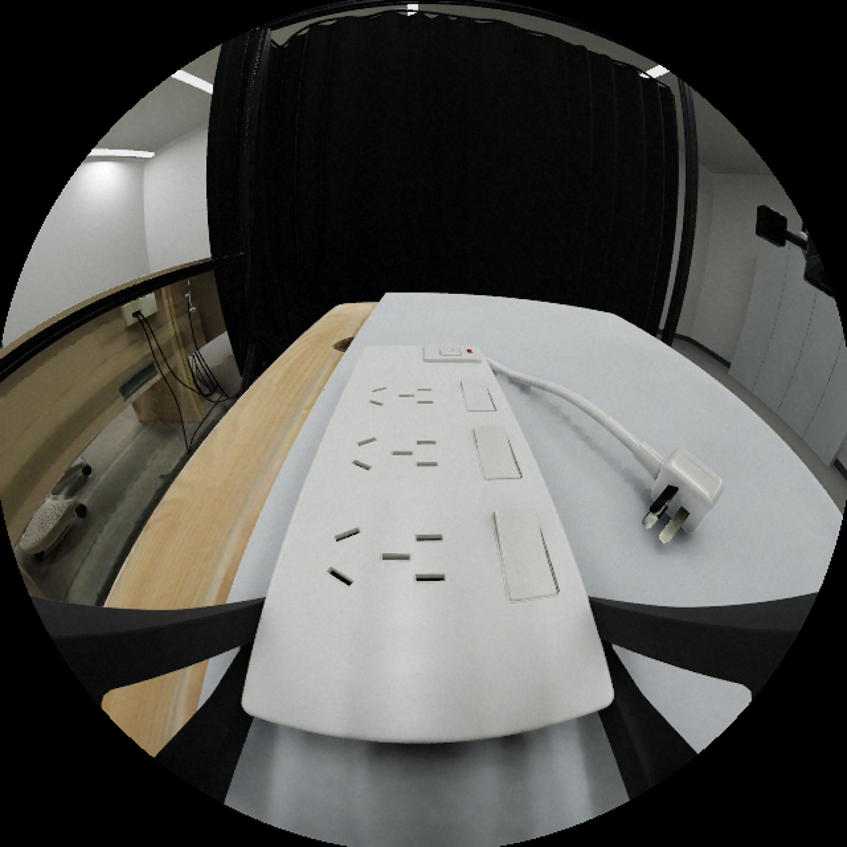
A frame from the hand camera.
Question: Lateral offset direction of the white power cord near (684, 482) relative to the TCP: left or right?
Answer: right

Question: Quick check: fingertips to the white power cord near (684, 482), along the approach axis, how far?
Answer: about 2.4 centimeters

